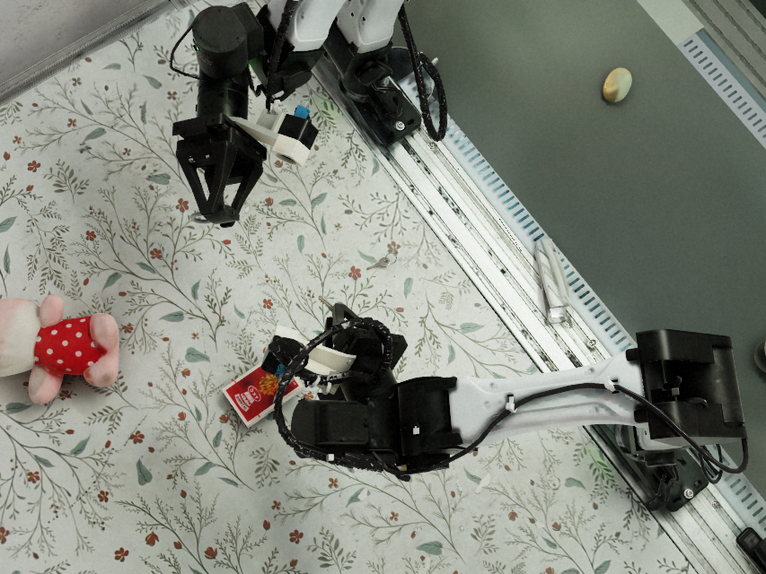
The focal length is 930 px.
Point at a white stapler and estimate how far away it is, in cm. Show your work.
Pixel: (556, 314)
Edges: (546, 239), (560, 322)
Size in the image = sqrt((560 - 546)**2 + (322 - 239)**2) = 84 px
True size ~ 11.4 cm
Depth = focal length * true size / size in the image = 930 * 11.4 / 84 = 126.2 cm
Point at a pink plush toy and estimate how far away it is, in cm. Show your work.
Pixel: (52, 343)
Edges: (31, 301), (51, 399)
Size in the image = sqrt((51 - 31)**2 + (399 - 301)**2) = 100 px
True size ~ 12.4 cm
Depth = focal length * true size / size in the image = 930 * 12.4 / 100 = 115.3 cm
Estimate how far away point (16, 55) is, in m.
1.294
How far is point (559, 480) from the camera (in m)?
1.192
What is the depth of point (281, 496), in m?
1.163
